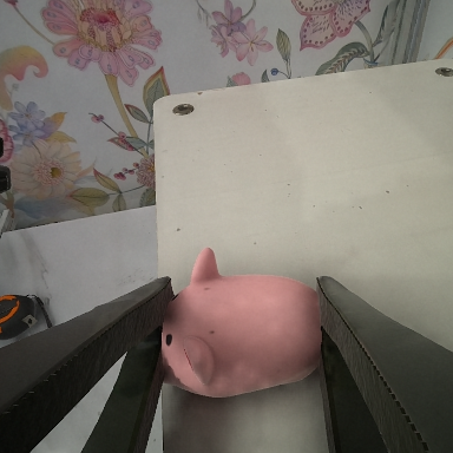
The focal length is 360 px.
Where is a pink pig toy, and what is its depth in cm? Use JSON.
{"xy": [207, 346], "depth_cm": 7.8}
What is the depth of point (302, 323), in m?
0.08
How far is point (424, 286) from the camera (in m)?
0.11
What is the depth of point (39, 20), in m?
0.48
